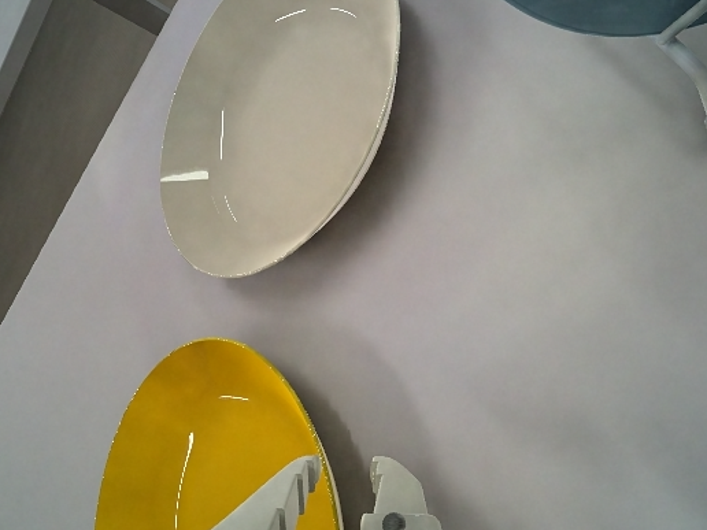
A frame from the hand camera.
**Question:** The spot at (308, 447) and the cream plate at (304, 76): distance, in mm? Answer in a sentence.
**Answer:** The distance separating the spot at (308, 447) and the cream plate at (304, 76) is roughly 214 millimetres.

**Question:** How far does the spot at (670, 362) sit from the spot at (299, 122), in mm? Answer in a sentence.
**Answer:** The distance of the spot at (299, 122) from the spot at (670, 362) is about 234 millimetres.

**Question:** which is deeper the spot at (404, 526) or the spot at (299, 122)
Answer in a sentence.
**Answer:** Ranking the spot at (404, 526) and the spot at (299, 122) by depth, the farther comes out as the spot at (299, 122).

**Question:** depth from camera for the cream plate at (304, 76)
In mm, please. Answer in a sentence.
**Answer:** The cream plate at (304, 76) appears at a camera distance of 315 millimetres.

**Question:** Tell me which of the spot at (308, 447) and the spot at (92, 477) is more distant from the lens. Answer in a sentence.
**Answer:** Of the spot at (308, 447) and the spot at (92, 477), the more remote from the camera is the spot at (92, 477).

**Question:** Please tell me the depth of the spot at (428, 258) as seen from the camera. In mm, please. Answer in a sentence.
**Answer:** The range from the camera to the spot at (428, 258) is 232 millimetres.

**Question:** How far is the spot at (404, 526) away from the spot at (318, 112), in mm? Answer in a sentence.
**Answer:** The distance of the spot at (404, 526) from the spot at (318, 112) is about 240 millimetres.

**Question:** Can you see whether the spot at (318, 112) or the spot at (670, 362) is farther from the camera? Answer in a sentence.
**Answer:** Measured from the camera, the farther of the spot at (318, 112) and the spot at (670, 362) is the spot at (318, 112).

